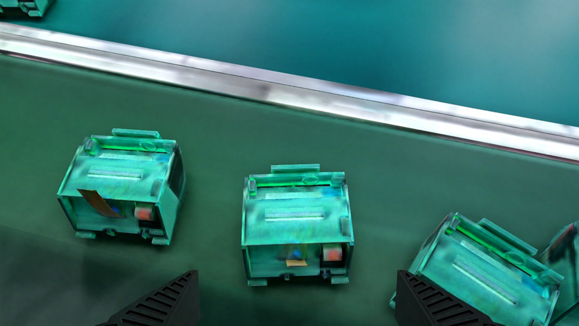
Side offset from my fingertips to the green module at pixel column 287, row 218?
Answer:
6 mm left.
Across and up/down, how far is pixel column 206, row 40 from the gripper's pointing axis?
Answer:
94 mm left; 160 mm up.
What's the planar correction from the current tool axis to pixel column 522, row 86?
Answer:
224 mm right; 111 mm up.
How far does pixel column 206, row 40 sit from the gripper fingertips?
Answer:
270 mm.
